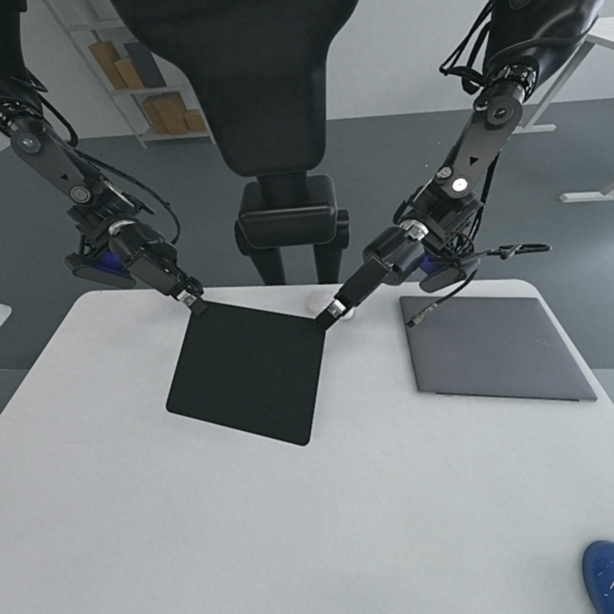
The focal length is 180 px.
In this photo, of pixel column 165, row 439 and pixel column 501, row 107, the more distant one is pixel column 165, row 439.
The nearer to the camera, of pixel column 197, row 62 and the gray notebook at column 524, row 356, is pixel column 197, row 62.
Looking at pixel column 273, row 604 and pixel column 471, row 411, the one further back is pixel column 471, row 411.
